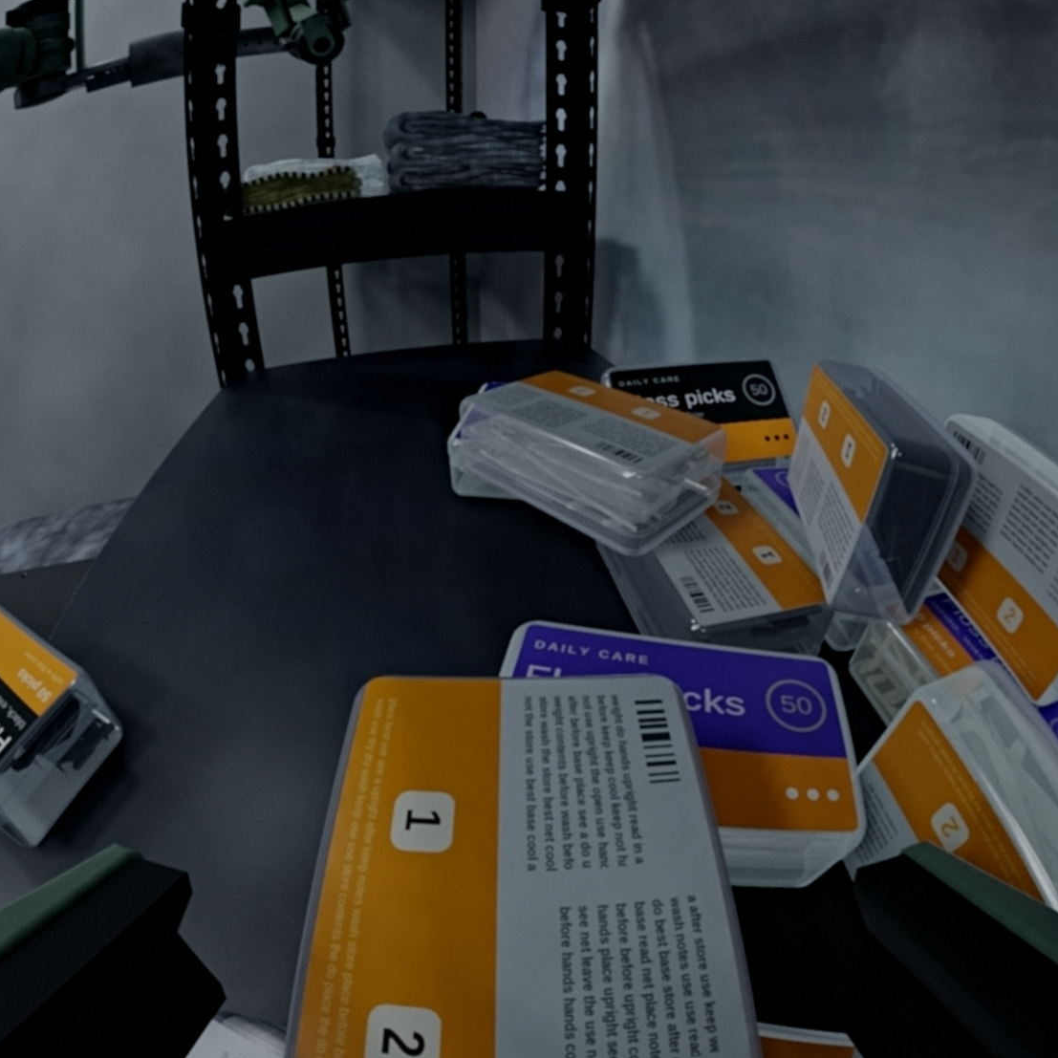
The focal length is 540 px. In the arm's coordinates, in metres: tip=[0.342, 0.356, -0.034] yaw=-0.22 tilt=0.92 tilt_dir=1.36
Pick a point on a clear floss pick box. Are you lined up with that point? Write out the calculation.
Clear floss pick box: at (580, 446)
Spot straight below the gripper: (522, 924)
Error right in the picture ≈ 0.019 m
Error up in the picture ≈ 0.127 m
Picture right, in the arm's axes = (cos(yaw), sin(yaw)) = (cos(-0.22), sin(-0.22)) = (0.976, -0.218)
Picture up, in the arm's axes = (-sin(yaw), cos(yaw)) = (0.218, 0.976)
Move = error right × picture right + error up × picture up = 0.019 × (0.976, -0.218) + 0.127 × (0.218, 0.976) = (0.046, 0.120) m
Target = tip + move = (0.342, 0.356) + (0.046, 0.120) = (0.388, 0.476) m
Distance to move = √(0.046² + 0.120²) = 0.129 m
Lined up (within 0.02 m)? 0.129 ≥ 0.02, so no
